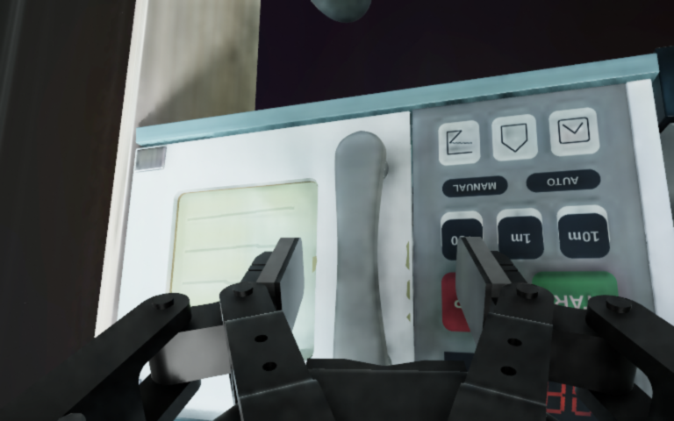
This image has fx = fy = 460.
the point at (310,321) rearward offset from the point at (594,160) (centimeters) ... 3
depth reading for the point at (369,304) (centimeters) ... 16
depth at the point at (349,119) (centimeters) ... 20
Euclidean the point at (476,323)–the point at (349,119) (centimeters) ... 11
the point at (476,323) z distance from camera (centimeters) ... 13
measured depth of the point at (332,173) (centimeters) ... 20
